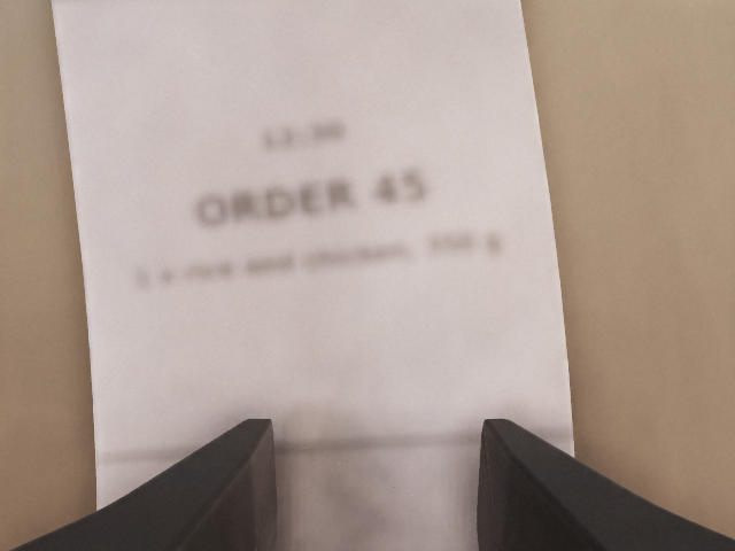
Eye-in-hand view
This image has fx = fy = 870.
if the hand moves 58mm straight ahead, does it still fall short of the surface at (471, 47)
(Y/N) N
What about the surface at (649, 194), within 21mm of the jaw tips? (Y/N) N
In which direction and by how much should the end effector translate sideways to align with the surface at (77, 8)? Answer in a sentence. In the left-right direction, the surface at (77, 8) is displaced from the claw by 37mm left.
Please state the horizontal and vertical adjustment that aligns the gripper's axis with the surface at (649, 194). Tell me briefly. Go 34mm right and 24mm up.
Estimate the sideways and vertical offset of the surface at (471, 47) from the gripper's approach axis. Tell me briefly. It's 12mm right and 41mm up.
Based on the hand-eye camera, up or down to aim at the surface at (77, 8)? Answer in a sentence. To point straight at the surface at (77, 8), the robot's hand shifts in its camera picture up.
